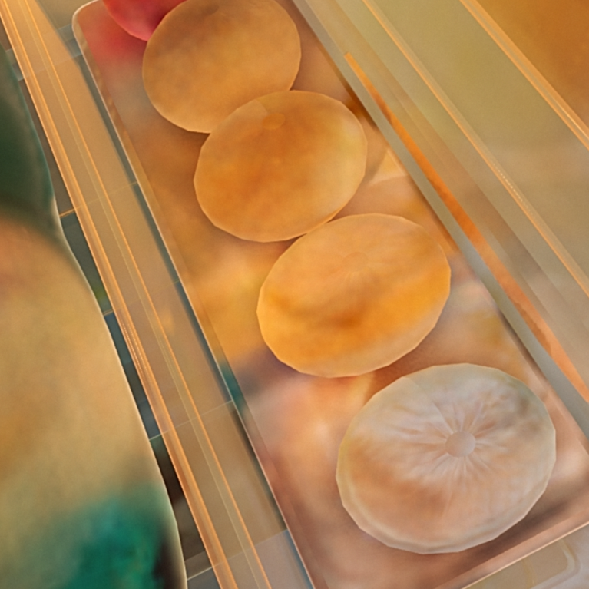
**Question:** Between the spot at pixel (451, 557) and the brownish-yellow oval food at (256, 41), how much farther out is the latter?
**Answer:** About 27 mm further away.

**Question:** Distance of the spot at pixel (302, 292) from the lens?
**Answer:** 133 mm, roughly.

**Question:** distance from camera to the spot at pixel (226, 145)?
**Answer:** 152 mm or so.

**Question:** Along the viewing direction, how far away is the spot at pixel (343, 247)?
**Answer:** Around 134 mm.

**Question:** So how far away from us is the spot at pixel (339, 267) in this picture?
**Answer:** Depth: 131 mm.

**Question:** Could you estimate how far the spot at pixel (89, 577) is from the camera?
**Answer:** Roughly 110 mm from the viewpoint.

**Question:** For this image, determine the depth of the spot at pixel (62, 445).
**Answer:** Somewhere near 122 mm.

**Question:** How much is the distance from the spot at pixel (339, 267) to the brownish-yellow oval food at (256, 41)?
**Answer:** approx 84 mm

